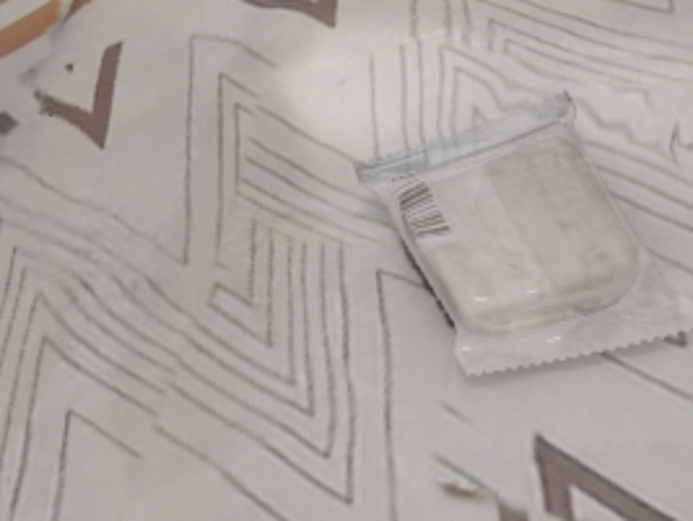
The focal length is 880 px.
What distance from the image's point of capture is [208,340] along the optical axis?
236 mm

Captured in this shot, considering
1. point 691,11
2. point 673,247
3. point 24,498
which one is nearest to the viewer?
point 24,498

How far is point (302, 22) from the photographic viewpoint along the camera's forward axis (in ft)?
0.924

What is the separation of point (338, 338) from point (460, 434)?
42 millimetres

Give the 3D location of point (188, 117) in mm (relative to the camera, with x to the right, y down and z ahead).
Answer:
(-49, -44, 272)

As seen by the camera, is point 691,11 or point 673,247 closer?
point 673,247

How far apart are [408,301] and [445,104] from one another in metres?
0.065

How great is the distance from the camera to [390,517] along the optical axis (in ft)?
0.651

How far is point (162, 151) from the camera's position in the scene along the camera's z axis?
0.268 metres

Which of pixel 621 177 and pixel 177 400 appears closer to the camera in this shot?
pixel 177 400

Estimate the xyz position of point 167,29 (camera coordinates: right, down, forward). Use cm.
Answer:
(-6.0, -7.6, 29.2)

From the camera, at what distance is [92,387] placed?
22.6 centimetres

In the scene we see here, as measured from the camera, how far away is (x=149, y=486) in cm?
21.0

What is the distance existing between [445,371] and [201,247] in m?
0.081

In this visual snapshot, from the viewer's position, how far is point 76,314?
236mm

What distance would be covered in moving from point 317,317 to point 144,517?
2.73 inches

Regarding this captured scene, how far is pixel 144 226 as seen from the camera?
255mm
